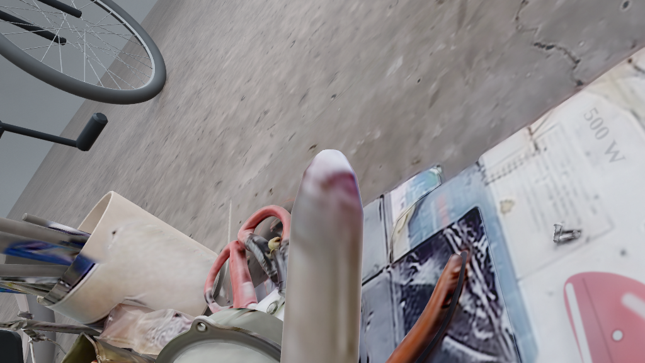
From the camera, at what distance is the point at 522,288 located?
252 millimetres

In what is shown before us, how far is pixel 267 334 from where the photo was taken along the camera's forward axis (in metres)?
0.295

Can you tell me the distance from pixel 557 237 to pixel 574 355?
5.5 centimetres

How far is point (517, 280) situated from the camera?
257mm

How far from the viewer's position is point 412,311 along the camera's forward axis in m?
0.299

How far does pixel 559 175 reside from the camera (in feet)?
0.891

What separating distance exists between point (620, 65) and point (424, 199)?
130mm

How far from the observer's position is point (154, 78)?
163.4 cm

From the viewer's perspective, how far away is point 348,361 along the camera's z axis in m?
0.102

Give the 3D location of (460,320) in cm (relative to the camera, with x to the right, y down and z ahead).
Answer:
(6.8, 6.8, 26.9)

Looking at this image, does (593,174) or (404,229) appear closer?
(593,174)

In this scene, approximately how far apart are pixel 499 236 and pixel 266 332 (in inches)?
5.22

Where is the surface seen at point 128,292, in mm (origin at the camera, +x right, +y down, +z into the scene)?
(-166, 95, 471)

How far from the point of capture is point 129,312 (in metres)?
0.459

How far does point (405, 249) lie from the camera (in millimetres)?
333

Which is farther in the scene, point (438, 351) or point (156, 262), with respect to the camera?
point (156, 262)

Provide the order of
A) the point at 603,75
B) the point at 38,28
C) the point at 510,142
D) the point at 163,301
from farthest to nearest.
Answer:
the point at 38,28 → the point at 163,301 → the point at 510,142 → the point at 603,75

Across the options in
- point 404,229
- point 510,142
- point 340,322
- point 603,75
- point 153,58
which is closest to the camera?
point 340,322

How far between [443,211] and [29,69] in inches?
50.33

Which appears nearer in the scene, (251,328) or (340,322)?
(340,322)

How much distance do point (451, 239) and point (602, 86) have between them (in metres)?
0.110

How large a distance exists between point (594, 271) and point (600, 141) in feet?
0.226

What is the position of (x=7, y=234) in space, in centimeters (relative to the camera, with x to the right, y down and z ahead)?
(-24.0, 4.0, 42.0)
